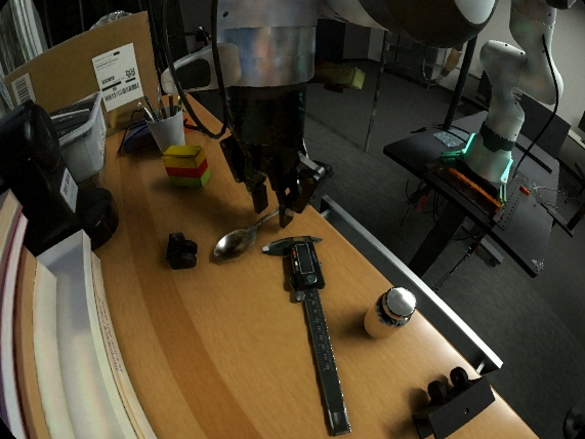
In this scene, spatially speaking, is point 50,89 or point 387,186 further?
point 387,186

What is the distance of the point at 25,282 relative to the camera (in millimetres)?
129

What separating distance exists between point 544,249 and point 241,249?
2.562 feet

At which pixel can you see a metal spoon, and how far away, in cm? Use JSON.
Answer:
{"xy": [239, 245], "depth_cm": 30.4}

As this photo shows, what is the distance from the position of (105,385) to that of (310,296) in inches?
8.82

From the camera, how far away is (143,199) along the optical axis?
364mm

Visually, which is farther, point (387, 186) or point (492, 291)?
point (387, 186)

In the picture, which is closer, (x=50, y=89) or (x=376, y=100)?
(x=50, y=89)

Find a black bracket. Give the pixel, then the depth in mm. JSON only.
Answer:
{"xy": [477, 398], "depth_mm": 140}

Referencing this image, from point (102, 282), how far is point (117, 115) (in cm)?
50.5

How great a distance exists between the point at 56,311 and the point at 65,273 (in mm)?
49

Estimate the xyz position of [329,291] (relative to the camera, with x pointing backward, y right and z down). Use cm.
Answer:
(-26.6, 4.1, 8.1)

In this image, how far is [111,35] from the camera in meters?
0.359

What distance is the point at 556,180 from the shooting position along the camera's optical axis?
0.669 meters

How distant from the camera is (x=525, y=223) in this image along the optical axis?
0.496 metres

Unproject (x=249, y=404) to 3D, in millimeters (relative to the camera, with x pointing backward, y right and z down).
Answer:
(-183, -40, 172)

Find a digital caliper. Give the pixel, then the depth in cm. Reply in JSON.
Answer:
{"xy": [302, 255], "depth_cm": 28.1}

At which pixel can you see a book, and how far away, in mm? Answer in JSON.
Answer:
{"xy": [16, 237], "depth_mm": 130}

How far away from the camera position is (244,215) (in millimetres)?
341

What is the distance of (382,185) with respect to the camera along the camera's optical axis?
6.082 feet

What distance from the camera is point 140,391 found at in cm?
17.7
